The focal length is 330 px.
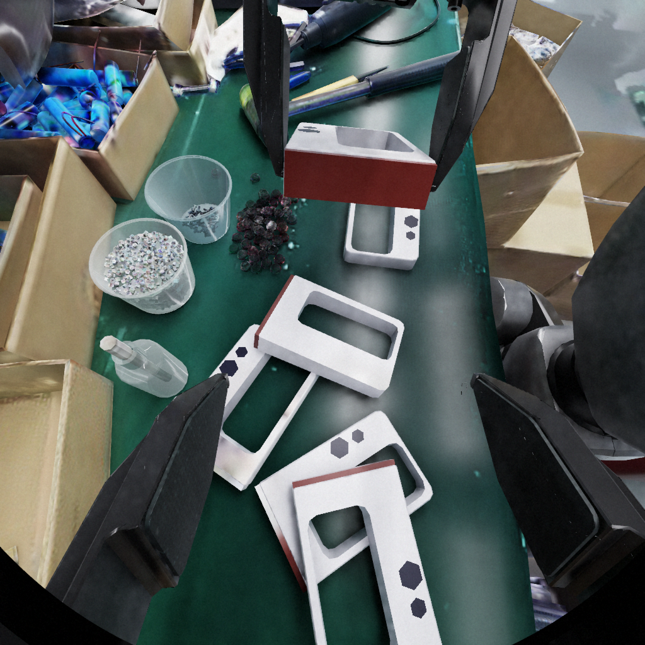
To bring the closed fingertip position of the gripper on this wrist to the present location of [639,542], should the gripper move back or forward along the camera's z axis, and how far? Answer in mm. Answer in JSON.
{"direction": "back", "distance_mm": 52}

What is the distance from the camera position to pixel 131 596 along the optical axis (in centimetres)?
6.6

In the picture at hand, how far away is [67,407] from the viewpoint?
198 millimetres

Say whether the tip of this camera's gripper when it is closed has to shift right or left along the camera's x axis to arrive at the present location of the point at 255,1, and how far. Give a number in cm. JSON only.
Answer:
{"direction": "left", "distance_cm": 3.4}

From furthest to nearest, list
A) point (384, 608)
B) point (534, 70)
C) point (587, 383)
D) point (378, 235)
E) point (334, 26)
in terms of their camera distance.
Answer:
point (534, 70), point (334, 26), point (378, 235), point (587, 383), point (384, 608)

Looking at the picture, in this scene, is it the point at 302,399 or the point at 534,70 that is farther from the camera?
the point at 534,70

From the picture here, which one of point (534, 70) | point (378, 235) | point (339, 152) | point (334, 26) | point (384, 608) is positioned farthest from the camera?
point (534, 70)

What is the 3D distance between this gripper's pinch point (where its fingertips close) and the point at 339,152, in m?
0.096

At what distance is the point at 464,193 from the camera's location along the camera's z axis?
34.6 centimetres

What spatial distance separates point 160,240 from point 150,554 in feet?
0.805

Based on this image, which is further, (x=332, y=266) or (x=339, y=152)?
(x=332, y=266)

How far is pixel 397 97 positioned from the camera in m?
0.400

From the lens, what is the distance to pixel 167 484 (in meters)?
0.068

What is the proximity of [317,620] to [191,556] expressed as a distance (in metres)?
0.092

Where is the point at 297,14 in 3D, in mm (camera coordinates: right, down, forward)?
(-33, -406, 435)

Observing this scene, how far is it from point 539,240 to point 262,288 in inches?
33.98

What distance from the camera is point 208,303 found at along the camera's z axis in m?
0.286

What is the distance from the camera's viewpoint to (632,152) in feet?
3.954

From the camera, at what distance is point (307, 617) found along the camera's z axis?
8.13 inches

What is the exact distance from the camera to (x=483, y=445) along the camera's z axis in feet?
0.820

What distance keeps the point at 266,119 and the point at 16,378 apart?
0.768 feet

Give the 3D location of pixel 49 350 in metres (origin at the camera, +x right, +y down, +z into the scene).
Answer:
(-0.184, 0.019, 0.223)

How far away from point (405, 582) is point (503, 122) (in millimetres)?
947

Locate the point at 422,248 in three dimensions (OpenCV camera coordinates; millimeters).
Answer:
(96, -71, 317)

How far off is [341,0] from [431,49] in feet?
1.287

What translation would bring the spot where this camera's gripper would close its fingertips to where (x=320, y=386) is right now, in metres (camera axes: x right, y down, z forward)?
(-0.011, 0.032, 0.151)
